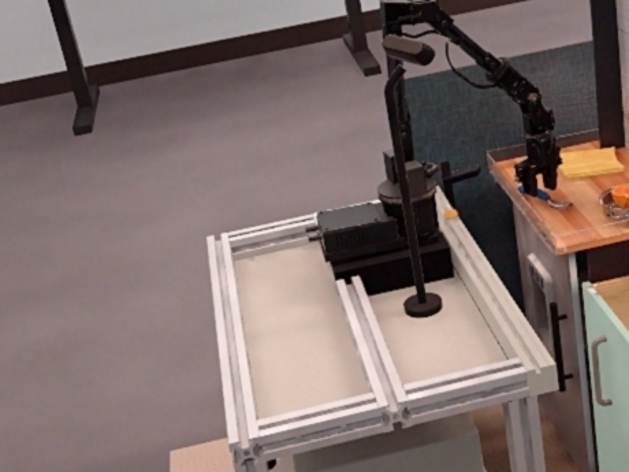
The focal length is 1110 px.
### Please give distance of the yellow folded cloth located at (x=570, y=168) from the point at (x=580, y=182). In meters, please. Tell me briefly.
About 0.05 meters, straight-line.

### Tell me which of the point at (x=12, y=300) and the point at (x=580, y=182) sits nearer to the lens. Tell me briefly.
The point at (x=580, y=182) is nearer.

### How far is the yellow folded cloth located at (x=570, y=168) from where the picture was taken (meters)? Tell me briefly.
It's roughly 1.95 meters from the lens.

